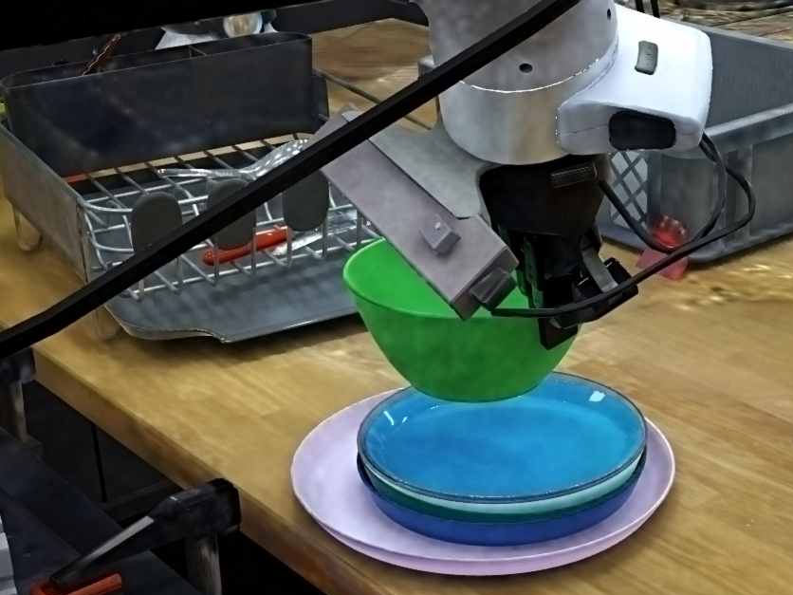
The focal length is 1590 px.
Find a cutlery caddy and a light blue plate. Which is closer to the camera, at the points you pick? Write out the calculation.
Cutlery caddy: at (227, 75), depth ≈ 150.4 cm
Light blue plate: at (562, 501), depth ≈ 93.5 cm
Compare the depths: 93.5 < 150.4
Answer: light blue plate
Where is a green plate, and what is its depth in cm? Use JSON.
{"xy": [475, 515], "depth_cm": 93.3}
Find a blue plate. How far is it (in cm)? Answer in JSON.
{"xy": [466, 532], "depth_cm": 94.2}
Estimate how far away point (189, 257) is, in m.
1.356
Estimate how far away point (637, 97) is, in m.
0.724
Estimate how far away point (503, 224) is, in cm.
79.7
